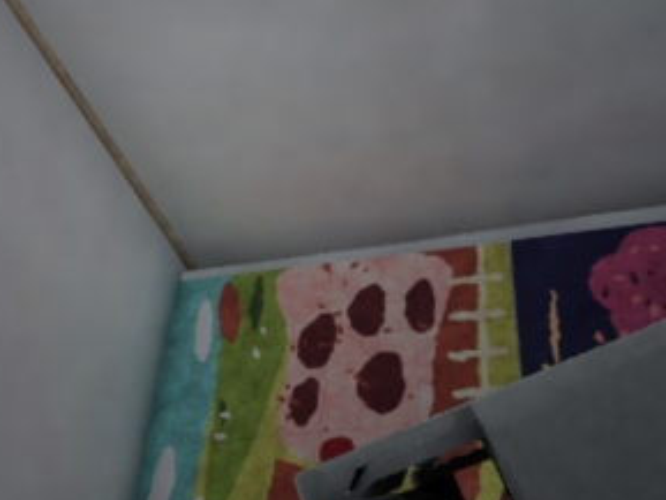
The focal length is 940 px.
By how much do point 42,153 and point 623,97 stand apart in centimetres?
32.6

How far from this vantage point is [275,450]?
0.55m

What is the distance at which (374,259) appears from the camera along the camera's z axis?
61.6 cm

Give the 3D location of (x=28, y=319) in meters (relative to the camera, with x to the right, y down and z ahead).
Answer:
(-0.158, 0.036, 0.478)

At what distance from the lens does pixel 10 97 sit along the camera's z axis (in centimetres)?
48.5

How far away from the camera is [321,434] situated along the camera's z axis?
55.0cm

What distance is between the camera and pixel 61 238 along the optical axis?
20.37 inches

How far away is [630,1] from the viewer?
0.48m

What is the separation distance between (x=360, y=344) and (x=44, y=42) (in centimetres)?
25.9

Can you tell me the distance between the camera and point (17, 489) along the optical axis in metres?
0.45

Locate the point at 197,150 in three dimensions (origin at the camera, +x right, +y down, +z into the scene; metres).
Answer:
(-0.086, -0.063, 0.585)

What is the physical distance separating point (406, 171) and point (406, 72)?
0.08 m

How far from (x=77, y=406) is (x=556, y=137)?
12.45 inches

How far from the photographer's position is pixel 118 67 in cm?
53.2

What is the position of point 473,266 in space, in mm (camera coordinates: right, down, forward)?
(86, 9, 590)

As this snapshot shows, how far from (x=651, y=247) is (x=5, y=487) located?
37.9 centimetres

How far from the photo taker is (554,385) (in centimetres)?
24.3

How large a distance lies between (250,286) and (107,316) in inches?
4.38
